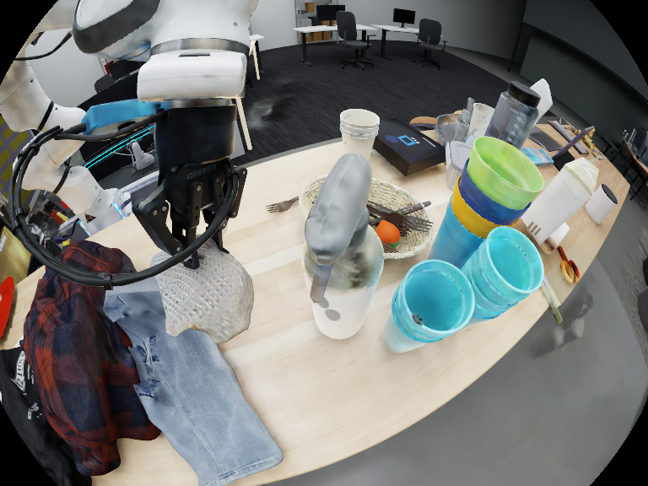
**Question:** So how far away from us is the green cup near 508,173 in this picture in mm?
**Answer:** About 241 millimetres.

**Question:** How do the surface at 342,373 and the dark red plaid shirt near 86,391 compare, which is closer to the camera?
**Answer:** The dark red plaid shirt near 86,391.

**Question:** Depth-wise, which is further back, the blue cup near 429,281 or the surface at 305,249?
**Answer:** The blue cup near 429,281.

**Question:** Say which is nearer to the lens: the flat black box near 396,147 or the surface at 535,264.
**Answer:** The surface at 535,264.

**Question:** Between the green cup near 508,173 and the blue cup near 429,281, how far is it in mm?
**Answer:** About 172 millimetres.

**Question:** how far apart the surface at 535,264 and the flat black box near 396,147
Use mm.
**Answer:** About 388 millimetres.

**Question:** Find which of the surface at 160,13 and the surface at 196,172 lies farther from the camera.
**Answer:** The surface at 196,172.

**Question:** How far away does the surface at 416,272 sit from the point where this was shot in mm?
**Answer:** About 237 millimetres.

